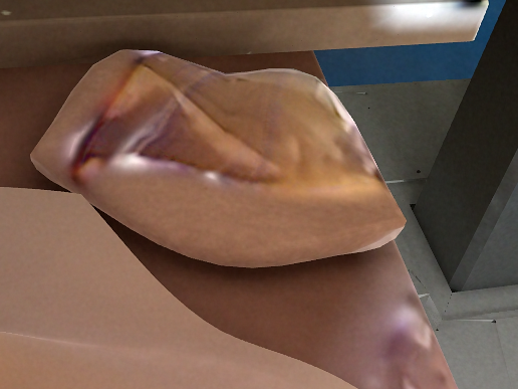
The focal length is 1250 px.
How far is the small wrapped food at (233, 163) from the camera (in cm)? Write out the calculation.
Real span: about 16.9 cm
Opposite edges: (41, 139), (386, 183)
Span in pixels = sqrt((386 - 41)^2 + (183 - 139)^2) = 348 px
Distance = focal length * real span / span in pixels = 1250 * 16.9 / 348 = 60.7 cm
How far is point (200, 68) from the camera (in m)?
0.66
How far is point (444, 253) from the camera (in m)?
1.30
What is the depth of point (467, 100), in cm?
123.3
